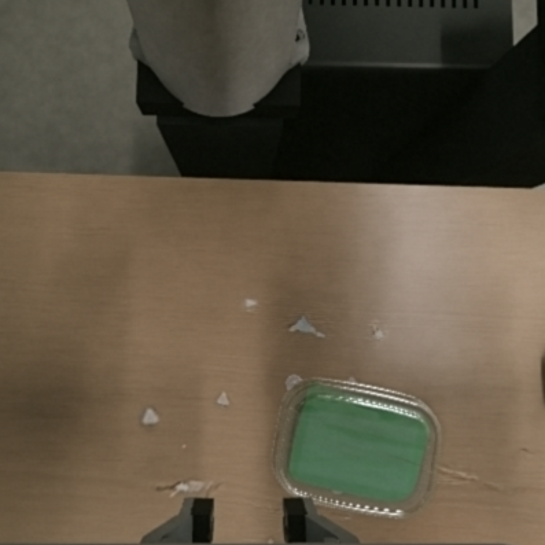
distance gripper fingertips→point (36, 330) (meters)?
0.284
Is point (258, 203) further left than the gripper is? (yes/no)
No.
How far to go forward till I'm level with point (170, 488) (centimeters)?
17.1
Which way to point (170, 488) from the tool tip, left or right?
left
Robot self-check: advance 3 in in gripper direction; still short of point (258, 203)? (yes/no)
Yes.
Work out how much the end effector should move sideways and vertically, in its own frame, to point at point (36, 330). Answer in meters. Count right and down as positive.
-0.221, -0.089
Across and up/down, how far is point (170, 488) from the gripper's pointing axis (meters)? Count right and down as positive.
-0.077, 0.072
